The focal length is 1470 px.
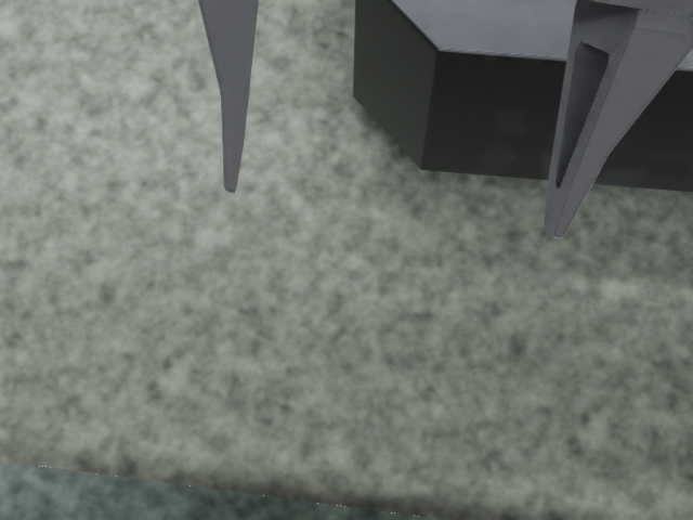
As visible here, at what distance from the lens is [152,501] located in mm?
1141

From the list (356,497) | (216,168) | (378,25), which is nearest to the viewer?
(378,25)

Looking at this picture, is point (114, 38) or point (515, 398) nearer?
point (515, 398)

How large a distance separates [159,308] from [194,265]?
0.045m

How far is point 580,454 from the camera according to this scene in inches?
45.50

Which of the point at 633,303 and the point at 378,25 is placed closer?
the point at 378,25

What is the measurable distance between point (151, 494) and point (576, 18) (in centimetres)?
75.4

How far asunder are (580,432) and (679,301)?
139 mm

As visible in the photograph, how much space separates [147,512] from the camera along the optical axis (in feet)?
3.732

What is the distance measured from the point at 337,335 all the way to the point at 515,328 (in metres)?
0.145

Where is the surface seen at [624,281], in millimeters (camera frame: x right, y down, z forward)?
(228, 17, 1204)

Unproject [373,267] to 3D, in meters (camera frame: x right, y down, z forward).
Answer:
(0.022, 0.006, 1.207)

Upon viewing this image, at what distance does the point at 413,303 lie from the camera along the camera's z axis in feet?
3.925

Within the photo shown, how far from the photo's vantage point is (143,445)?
115.5 cm

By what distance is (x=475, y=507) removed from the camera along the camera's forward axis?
3.743ft

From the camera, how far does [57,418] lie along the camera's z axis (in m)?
1.162

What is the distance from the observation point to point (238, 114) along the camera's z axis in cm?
42.4

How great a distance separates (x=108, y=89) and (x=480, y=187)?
1.080ft

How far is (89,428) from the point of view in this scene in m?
1.160

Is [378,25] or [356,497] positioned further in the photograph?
[356,497]

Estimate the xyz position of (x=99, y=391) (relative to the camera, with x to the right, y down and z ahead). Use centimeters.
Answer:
(-19.8, 10.5, 117.0)

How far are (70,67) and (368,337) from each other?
35.2 cm

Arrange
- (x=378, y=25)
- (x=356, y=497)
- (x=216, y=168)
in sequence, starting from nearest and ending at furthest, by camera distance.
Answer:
(x=378, y=25) → (x=356, y=497) → (x=216, y=168)
